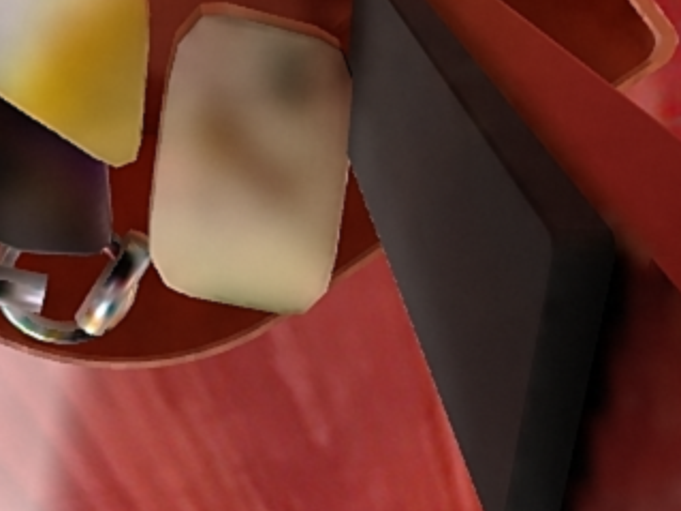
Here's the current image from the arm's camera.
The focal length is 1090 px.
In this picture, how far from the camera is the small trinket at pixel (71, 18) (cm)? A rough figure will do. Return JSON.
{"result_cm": 10}
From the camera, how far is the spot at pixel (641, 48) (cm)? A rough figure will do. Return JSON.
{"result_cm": 13}
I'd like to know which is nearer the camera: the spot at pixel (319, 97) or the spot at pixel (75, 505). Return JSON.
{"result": "spot at pixel (319, 97)"}
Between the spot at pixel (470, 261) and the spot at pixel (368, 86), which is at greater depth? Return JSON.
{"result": "spot at pixel (368, 86)"}
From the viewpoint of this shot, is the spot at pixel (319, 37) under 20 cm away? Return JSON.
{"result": true}
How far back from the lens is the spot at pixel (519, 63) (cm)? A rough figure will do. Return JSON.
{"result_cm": 8}
